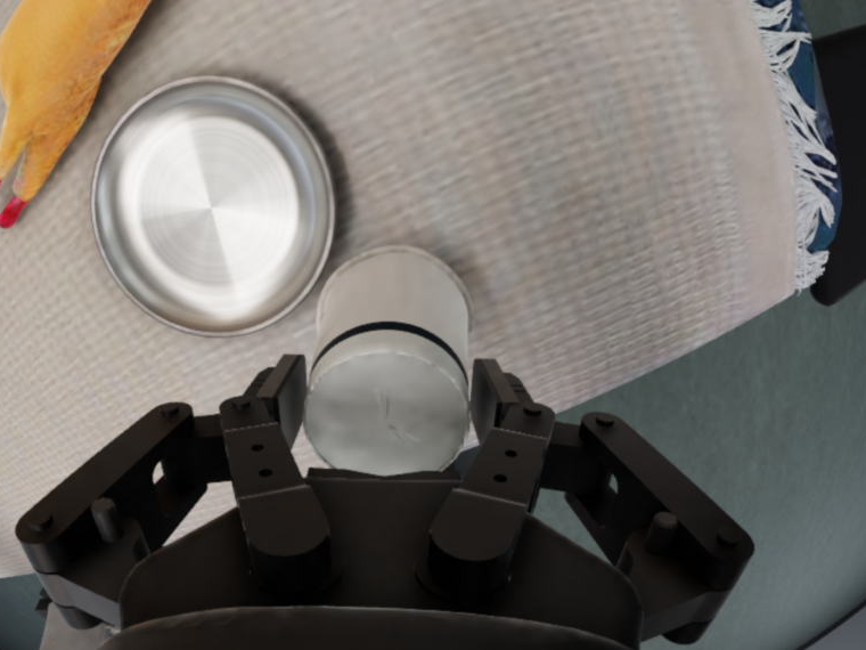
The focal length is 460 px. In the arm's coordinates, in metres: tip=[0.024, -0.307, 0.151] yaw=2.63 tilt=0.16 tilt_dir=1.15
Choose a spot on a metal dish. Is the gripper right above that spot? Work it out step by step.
Metal dish: at (219, 198)
Going straight down, the gripper lands at: (390, 282)
Offset right in the picture ~ -0.090 m
Offset up in the picture ~ 0.047 m
Picture right, in the arm's axes = (cos(yaw), sin(yaw)) = (cos(2.63), sin(2.63)) = (-0.872, 0.490)
Picture up, in the arm's axes = (-sin(yaw), cos(yaw)) = (-0.490, -0.872)
Move = offset right * picture right + offset up * picture up = -0.090 * (-0.872, 0.490) + 0.047 * (-0.490, -0.872) = (0.055, -0.085) m
Target = tip + move = (0.024, -0.307) + (0.055, -0.085) = (0.079, -0.392) m
Length of the move = sqrt(0.055**2 + (-0.085)**2) = 0.101 m
Lined up (within 0.02 m)? 0.101 >= 0.02, so no
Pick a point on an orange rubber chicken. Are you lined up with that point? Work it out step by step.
Orange rubber chicken: at (54, 35)
Going straight down, the gripper lands at: (390, 282)
Offset right in the picture ~ -0.150 m
Offset up in the picture ~ 0.141 m
Picture right, in the arm's axes = (cos(yaw), sin(yaw)) = (cos(2.63), sin(2.63)) = (-0.872, 0.490)
Picture up, in the arm's axes = (-sin(yaw), cos(yaw)) = (-0.490, -0.872)
Move = offset right * picture right + offset up * picture up = -0.150 * (-0.872, 0.490) + 0.141 * (-0.490, -0.872) = (0.062, -0.196) m
Target = tip + move = (0.024, -0.307) + (0.062, -0.196) = (0.086, -0.503) m
Length of the move = sqrt(0.062**2 + (-0.196)**2) = 0.206 m
Lined up (within 0.02 m)? 0.206 >= 0.02, so no
